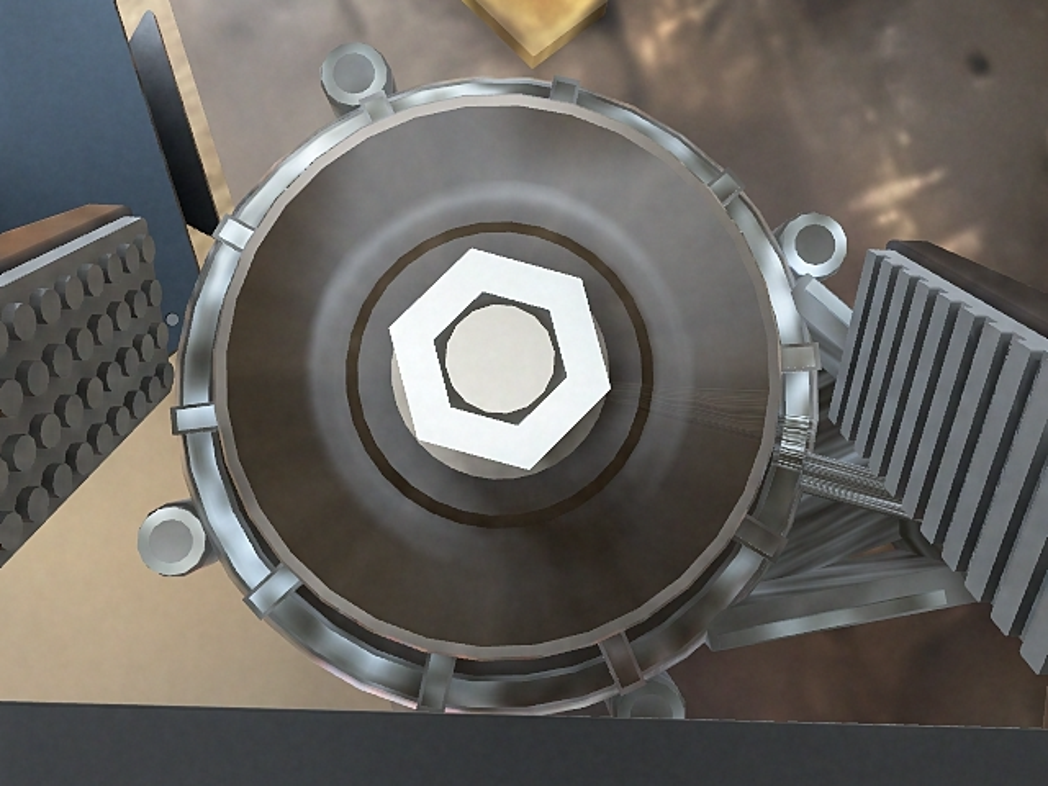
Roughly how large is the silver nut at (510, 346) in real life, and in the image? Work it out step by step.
Actual span ≈ 2.5 cm
Edge pixels: (419, 438), (579, 278)
Span in the image = √((579 - 419)² + (438 - 278)²) = 226 px
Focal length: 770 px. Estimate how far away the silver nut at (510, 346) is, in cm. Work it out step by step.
Depth = focal length · actual span / span in the image = 770 · 2.5 / 226 = 8.5 cm
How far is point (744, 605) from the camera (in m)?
0.14
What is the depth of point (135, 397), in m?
0.09
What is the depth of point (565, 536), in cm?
10.5
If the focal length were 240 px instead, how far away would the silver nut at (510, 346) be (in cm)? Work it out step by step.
Depth = focal length · actual span / span in the image = 240 · 2.5 / 226 = 2.7 cm
